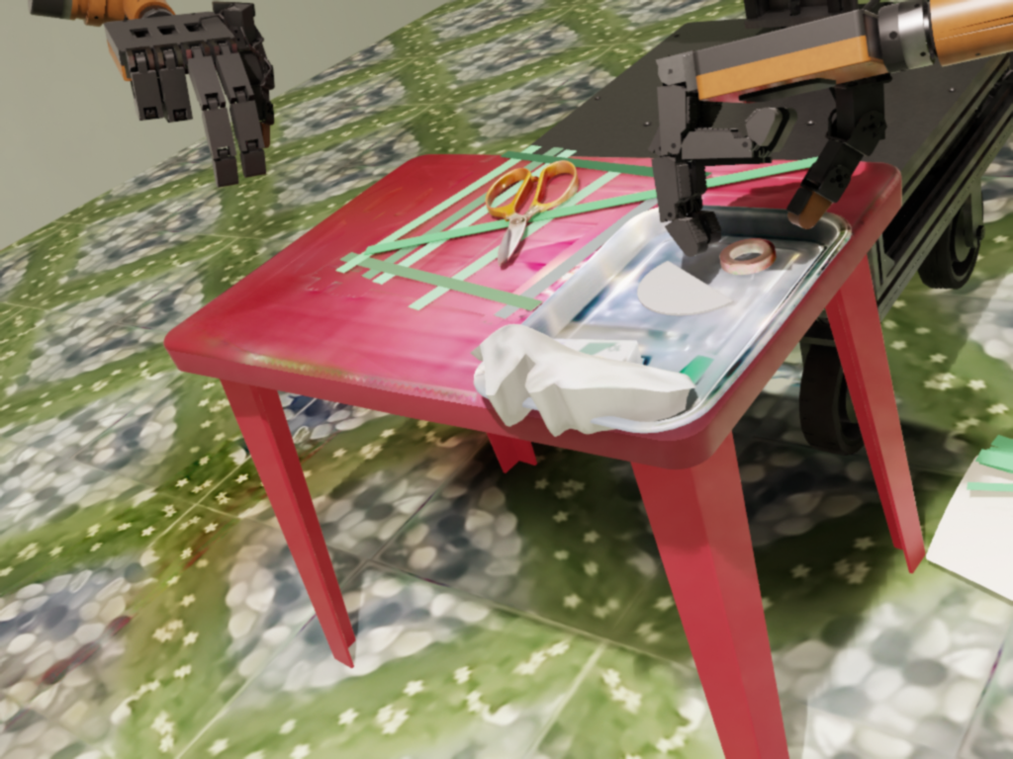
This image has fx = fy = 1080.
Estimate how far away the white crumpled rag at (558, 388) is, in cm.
76.3
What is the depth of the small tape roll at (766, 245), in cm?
86.8
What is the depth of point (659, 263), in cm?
93.7
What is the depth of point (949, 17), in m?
0.703
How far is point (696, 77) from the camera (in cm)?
75.6
